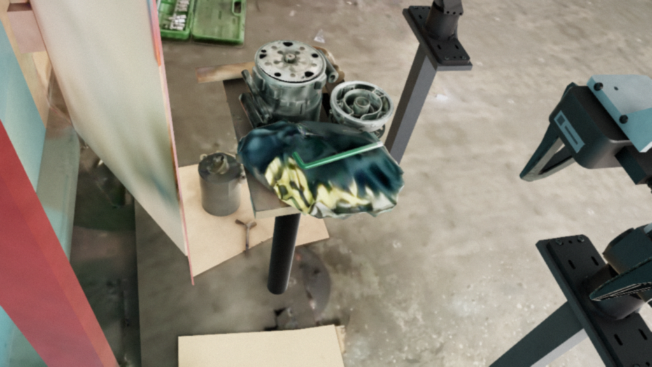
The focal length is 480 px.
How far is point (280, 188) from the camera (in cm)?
69.4
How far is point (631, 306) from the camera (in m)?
0.598
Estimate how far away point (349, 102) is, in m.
0.831
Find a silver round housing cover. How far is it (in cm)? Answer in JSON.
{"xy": [360, 100], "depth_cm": 81.7}
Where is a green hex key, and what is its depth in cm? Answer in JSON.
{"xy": [347, 153], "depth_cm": 68.0}
